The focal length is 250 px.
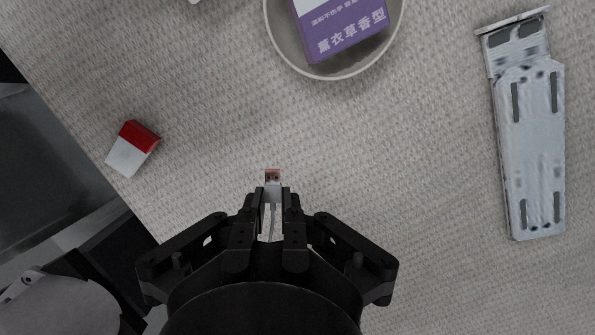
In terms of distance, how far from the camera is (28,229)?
36.2cm

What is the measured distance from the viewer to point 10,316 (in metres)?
0.27

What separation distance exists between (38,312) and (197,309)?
0.40 meters

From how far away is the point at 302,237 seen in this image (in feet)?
0.43

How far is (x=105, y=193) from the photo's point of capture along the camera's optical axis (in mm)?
494

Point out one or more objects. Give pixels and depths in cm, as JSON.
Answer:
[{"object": "white folding laptop stand", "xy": [536, 199], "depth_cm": 33.7}, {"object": "gray usb plug", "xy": [273, 198], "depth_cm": 20.2}, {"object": "purple soap package", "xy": [320, 20], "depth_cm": 21.8}]

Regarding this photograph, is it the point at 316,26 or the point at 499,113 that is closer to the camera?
the point at 316,26

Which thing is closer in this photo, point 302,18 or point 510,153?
point 302,18

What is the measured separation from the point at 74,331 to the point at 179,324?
38.3cm

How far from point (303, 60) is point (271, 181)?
14.3 cm

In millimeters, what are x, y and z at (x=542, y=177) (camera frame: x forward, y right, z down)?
(329, 296, 13)

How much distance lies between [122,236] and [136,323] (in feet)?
0.47

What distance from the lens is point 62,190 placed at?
0.43 meters

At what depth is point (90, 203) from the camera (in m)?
0.48

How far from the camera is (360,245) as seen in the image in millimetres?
134

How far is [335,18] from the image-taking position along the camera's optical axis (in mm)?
218

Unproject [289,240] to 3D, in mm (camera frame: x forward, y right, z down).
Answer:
(128, -5, 37)

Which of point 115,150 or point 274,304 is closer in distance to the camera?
point 274,304
